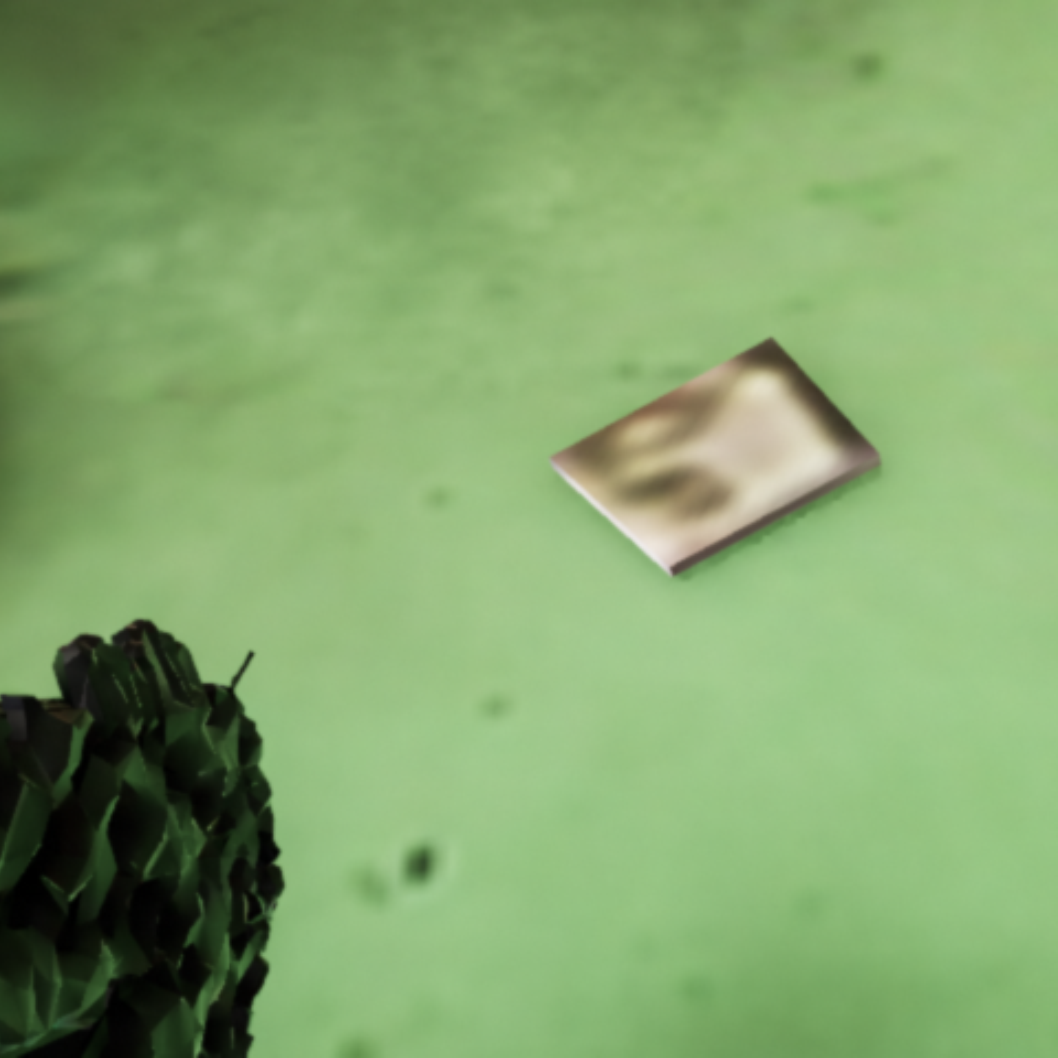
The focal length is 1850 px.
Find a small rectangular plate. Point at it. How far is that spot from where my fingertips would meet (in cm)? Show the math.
Where the fingertips would meet: pixel (703, 809), depth ≈ 9.7 cm
Small rectangular plate: pixel (697, 461), depth ≈ 15.8 cm
Ahead = object depth − fingertip depth = 15.8 − 9.7 = 6.1 cm
Right of the fingertips ≈ -0.3 cm
Down from the fingertips ≈ -2.0 cm
Total distance = √(ahead² + right² + down²) = √(6.1² + (-0.3)² + (-2.0)²) = 6.4 cm
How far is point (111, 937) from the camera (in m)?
0.08
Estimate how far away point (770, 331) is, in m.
0.17
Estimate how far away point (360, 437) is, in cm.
16.3
